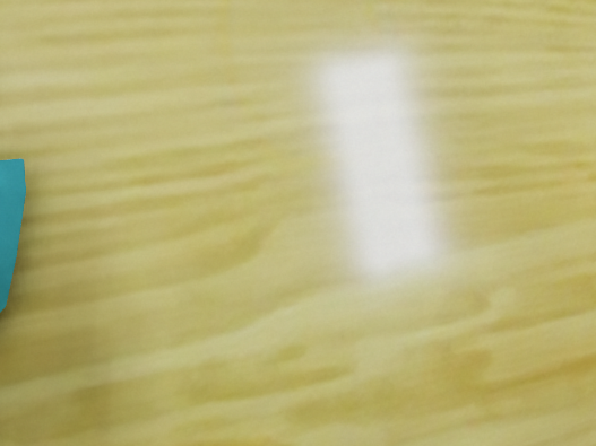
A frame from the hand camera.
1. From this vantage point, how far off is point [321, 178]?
25.9 centimetres
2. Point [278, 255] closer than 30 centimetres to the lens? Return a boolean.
True
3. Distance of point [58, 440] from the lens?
21.4 centimetres
